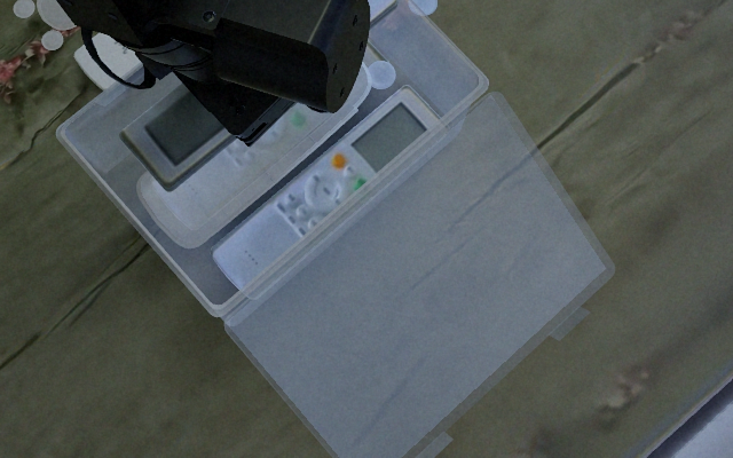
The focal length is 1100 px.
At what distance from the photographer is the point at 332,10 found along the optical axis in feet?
1.594

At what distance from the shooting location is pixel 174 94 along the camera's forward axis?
70.4 centimetres

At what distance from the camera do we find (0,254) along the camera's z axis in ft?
2.697

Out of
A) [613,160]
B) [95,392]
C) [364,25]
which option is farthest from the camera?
[613,160]

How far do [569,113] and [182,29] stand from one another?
426mm

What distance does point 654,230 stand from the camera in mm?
839

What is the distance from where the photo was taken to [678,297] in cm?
82.7

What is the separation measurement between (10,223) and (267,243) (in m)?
0.197

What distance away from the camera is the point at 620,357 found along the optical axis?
815mm

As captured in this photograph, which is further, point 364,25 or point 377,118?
point 377,118

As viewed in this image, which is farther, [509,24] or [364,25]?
[509,24]

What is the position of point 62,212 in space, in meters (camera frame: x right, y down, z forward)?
(-0.230, -0.013, 0.831)

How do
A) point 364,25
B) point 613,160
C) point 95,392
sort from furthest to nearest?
point 613,160 > point 95,392 > point 364,25

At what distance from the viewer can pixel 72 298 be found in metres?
0.815

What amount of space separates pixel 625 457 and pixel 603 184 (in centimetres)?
20.6

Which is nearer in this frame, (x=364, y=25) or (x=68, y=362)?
(x=364, y=25)

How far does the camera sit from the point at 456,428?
0.799 m

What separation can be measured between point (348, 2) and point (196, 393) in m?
0.394

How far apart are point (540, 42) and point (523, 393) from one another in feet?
0.912

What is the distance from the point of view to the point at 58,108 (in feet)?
2.794

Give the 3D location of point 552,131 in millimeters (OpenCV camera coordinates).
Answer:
(145, -76, 857)

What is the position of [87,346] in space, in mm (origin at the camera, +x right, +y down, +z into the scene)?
(-204, 86, 807)

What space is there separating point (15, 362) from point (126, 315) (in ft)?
0.283
